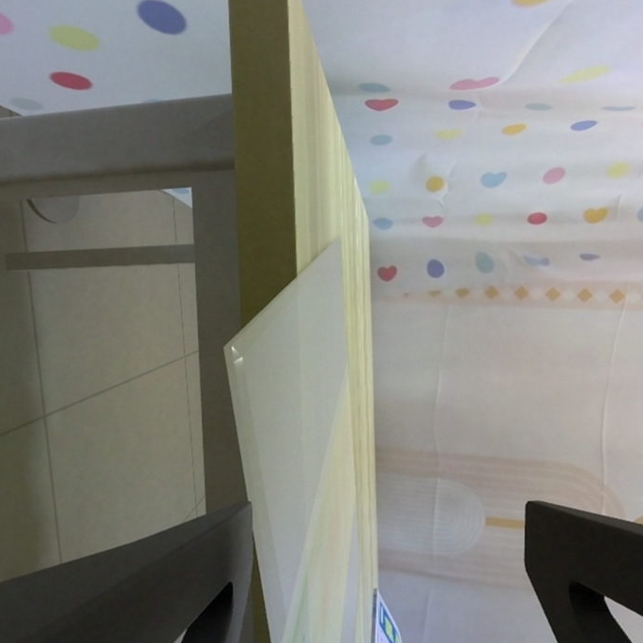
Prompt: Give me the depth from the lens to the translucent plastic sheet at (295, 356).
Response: 13.7 centimeters from the camera.

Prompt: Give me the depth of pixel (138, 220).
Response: 121.2 centimeters from the camera.

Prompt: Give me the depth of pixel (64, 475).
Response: 94.7 centimeters from the camera.

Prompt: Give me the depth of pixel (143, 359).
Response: 123.5 centimeters from the camera.

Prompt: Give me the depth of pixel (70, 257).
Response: 77.5 centimeters from the camera.

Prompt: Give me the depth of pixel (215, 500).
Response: 21.2 centimeters from the camera.

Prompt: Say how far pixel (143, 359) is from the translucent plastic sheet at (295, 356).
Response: It's about 123.4 centimeters.

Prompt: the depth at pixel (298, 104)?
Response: It's about 15.9 centimeters away.

